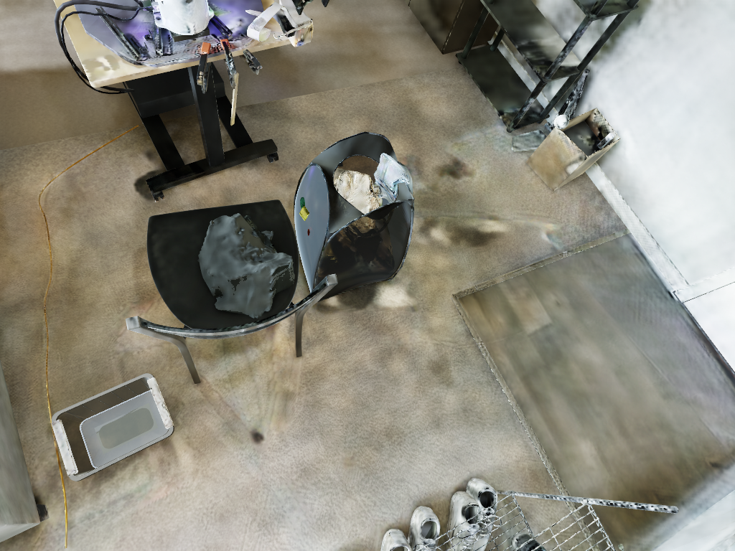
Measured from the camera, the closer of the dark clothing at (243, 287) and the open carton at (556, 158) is the dark clothing.
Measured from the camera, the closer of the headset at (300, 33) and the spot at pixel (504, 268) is the headset at (300, 33).
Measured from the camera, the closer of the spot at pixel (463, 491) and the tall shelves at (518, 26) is the spot at pixel (463, 491).
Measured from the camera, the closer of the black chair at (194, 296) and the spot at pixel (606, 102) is the black chair at (194, 296).
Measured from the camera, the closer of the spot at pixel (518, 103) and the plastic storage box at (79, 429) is the plastic storage box at (79, 429).
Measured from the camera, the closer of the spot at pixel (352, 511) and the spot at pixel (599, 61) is the spot at pixel (352, 511).
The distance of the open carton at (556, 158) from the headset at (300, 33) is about 1.5 m.
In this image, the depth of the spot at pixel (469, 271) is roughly 2.2 m.
